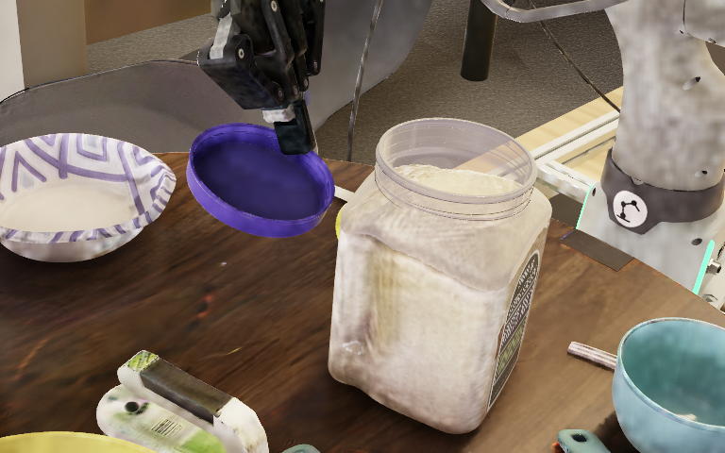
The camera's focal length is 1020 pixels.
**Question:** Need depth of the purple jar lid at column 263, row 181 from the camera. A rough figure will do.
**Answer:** About 65 centimetres.

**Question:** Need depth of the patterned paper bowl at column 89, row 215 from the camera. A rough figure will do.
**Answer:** About 74 centimetres.

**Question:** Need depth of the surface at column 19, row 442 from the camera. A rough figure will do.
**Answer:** About 47 centimetres.

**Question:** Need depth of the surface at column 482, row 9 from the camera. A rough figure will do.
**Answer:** About 149 centimetres.

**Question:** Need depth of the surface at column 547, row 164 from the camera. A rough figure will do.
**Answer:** About 131 centimetres.

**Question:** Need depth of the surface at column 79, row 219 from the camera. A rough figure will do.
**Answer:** About 74 centimetres.

